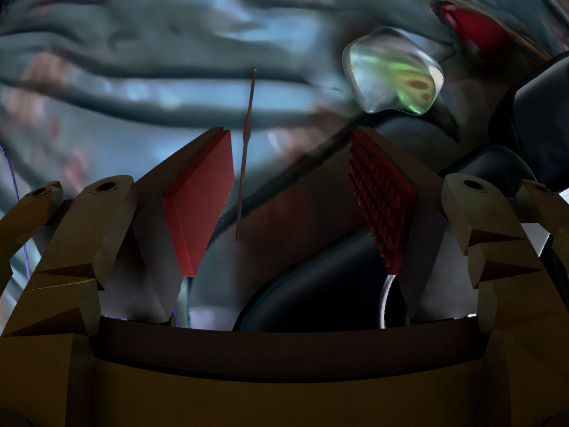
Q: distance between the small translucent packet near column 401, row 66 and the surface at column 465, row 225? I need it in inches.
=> The real-world distance between the small translucent packet near column 401, row 66 and the surface at column 465, row 225 is approximately 7.7 inches.
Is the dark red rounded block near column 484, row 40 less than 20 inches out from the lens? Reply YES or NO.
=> YES.
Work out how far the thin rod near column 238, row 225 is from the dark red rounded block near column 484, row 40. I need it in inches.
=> The distance separating the thin rod near column 238, row 225 and the dark red rounded block near column 484, row 40 is roughly 11.3 inches.
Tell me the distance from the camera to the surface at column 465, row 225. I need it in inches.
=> By my estimate, the surface at column 465, row 225 is 1.2 inches from the camera.
